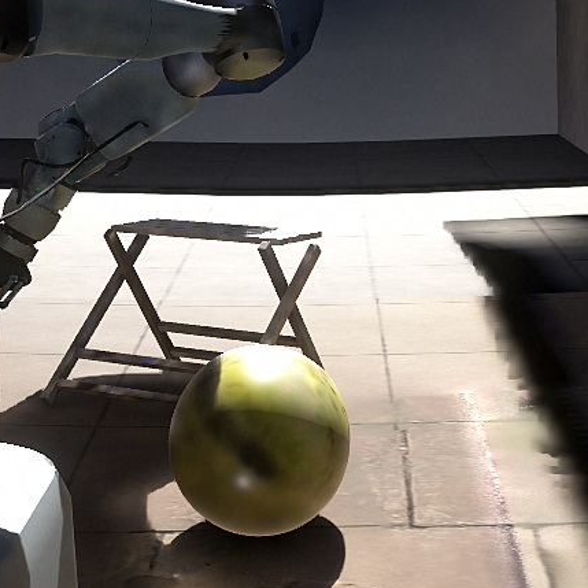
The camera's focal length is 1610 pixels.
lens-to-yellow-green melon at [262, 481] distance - 2.03 m
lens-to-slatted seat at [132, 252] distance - 2.98 m
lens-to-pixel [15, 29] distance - 1.67 m
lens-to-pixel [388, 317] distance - 3.52 m
